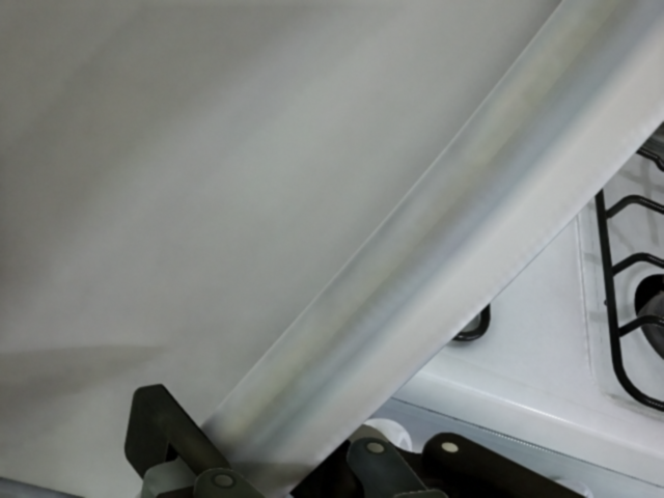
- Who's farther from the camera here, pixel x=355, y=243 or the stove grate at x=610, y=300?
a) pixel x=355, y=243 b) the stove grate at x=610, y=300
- b
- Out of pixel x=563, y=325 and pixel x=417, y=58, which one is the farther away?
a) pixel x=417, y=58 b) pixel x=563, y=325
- b
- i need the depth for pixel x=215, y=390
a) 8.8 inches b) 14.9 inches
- b
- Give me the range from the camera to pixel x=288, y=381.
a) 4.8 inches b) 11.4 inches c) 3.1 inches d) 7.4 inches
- b
